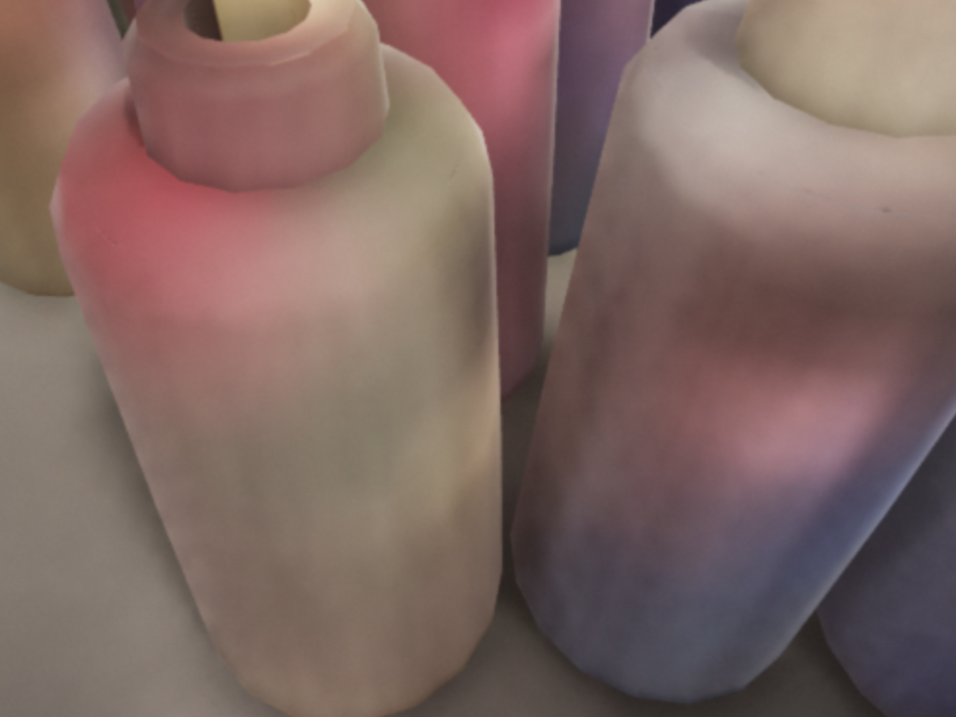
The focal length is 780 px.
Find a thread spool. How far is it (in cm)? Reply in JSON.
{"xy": [312, 564], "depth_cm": 10.0}
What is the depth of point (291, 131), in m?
0.07
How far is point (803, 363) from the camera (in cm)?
7.8
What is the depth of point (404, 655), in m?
0.13
